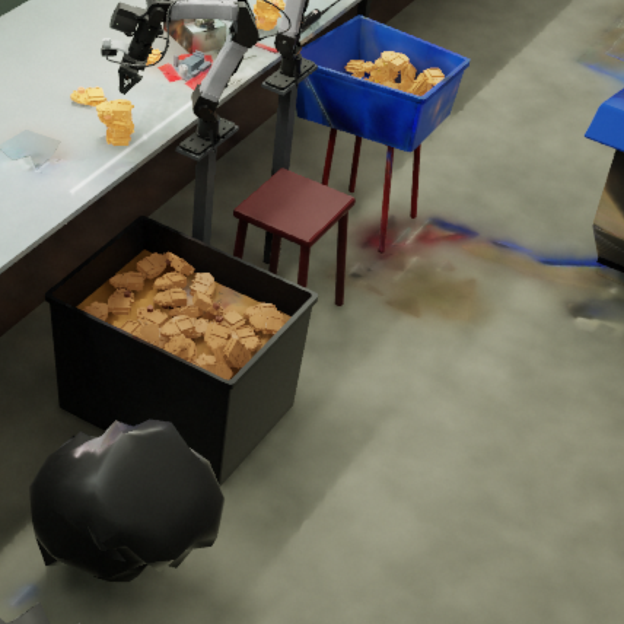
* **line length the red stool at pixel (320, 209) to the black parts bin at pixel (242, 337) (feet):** 2.0
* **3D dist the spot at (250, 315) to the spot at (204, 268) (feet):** 0.9
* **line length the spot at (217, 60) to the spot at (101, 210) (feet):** 4.1
